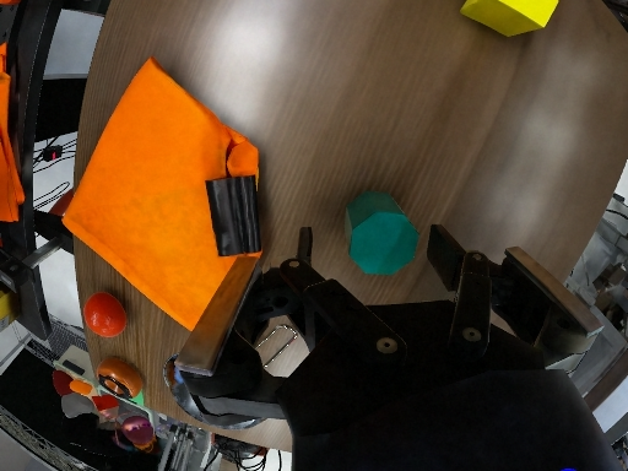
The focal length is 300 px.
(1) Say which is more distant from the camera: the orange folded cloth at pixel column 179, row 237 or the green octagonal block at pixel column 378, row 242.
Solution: orange folded cloth
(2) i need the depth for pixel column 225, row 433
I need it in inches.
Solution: 12.8
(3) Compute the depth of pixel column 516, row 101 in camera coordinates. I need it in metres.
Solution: 0.154
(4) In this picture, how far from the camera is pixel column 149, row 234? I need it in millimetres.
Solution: 181
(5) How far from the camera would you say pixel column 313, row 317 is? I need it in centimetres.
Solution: 9.8
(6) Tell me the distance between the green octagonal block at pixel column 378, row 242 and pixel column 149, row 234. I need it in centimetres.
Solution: 15.0
